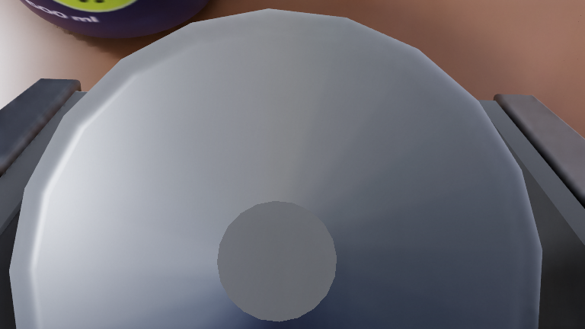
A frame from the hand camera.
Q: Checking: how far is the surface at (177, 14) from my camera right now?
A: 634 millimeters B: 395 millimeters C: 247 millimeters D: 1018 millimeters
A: C: 247 millimeters
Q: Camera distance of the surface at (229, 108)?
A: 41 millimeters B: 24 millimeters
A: B: 24 millimeters
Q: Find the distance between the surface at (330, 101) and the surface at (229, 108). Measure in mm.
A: 4 millimeters
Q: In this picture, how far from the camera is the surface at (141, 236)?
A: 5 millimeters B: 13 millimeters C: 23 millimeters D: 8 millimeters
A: C: 23 millimeters
